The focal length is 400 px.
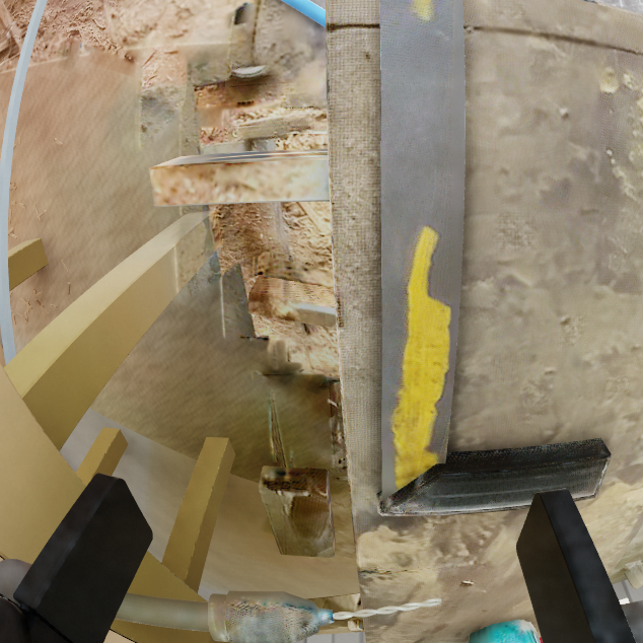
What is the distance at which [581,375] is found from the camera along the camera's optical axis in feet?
0.618

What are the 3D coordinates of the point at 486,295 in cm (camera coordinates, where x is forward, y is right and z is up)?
(17.9, 7.8, 1.2)

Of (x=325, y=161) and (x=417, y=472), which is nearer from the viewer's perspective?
(x=325, y=161)

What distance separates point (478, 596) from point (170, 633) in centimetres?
30.0

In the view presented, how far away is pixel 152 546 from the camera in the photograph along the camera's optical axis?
1561 millimetres

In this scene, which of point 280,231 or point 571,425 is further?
point 280,231

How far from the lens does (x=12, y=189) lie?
0.769 metres

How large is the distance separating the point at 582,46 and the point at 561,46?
12 mm

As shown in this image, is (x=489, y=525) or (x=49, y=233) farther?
(x=49, y=233)

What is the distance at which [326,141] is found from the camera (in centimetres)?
65.5

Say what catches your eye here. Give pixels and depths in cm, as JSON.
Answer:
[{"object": "teal tape measure", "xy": [496, 638], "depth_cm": 29.3}]

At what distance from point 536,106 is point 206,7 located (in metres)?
0.691

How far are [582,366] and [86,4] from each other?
990 millimetres

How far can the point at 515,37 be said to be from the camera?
128mm

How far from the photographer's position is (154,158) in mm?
704

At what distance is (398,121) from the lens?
150 mm

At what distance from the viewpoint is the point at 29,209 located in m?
0.792

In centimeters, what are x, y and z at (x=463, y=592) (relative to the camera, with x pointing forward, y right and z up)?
(28.7, 11.5, -24.6)
